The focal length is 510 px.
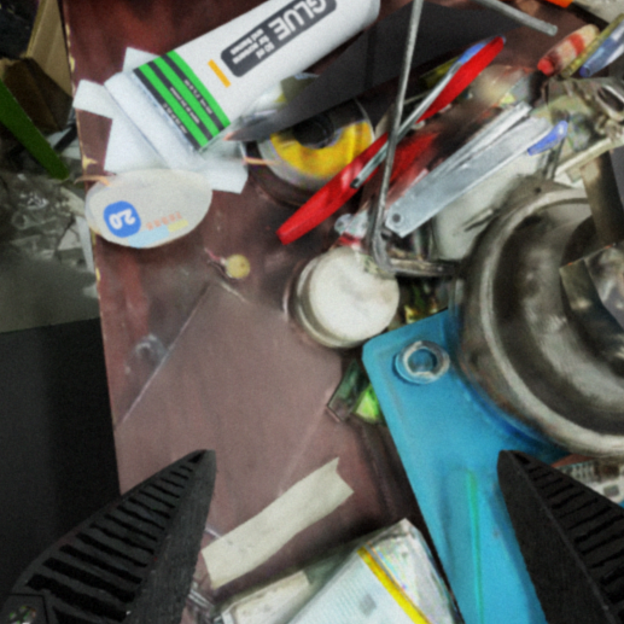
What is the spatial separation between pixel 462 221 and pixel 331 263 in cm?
5.9

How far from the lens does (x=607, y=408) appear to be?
187 mm

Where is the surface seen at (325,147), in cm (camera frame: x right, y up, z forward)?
(0.6, 7.1, 21.6)

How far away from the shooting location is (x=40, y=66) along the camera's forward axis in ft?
2.573

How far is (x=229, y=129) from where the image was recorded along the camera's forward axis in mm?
222

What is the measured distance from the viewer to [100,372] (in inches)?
26.22

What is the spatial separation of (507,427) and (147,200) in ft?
0.558

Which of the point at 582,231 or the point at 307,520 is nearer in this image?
the point at 582,231

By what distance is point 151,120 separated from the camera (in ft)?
0.696

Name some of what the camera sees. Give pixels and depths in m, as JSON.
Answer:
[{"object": "silver round container", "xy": [347, 298], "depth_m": 0.200}, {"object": "cream tape strip", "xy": [281, 523], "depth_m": 0.203}, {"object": "white glue tube", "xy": [221, 69], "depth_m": 0.209}]

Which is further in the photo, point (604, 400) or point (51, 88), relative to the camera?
point (51, 88)

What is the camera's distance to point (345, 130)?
21.8 cm

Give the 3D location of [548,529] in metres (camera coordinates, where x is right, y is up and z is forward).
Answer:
(0.054, -0.049, 0.115)

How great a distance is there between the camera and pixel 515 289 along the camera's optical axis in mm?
194

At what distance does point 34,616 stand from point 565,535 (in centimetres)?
10.7

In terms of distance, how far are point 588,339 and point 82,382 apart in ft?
2.065

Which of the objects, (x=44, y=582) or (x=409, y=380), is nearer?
(x=44, y=582)

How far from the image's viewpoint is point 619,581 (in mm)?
99
